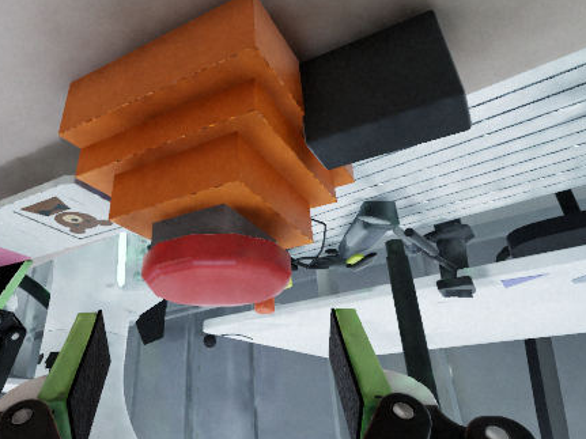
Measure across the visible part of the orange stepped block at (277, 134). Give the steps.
Actual size ≈ 13.5 cm
Edge pixels: (110, 221), (448, 47)
Apparent size = √((448 − 110)² + (221 − 47)²) = 380 px
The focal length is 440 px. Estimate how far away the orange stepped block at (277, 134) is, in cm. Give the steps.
Depth = focal length × actual size ÷ apparent size = 440 × 13.5 ÷ 380 = 15.6 cm
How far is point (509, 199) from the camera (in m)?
0.60
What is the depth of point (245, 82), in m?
0.15
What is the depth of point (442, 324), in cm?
92.8
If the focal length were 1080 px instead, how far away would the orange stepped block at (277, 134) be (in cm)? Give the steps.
Depth = focal length × actual size ÷ apparent size = 1080 × 13.5 ÷ 380 = 38.4 cm
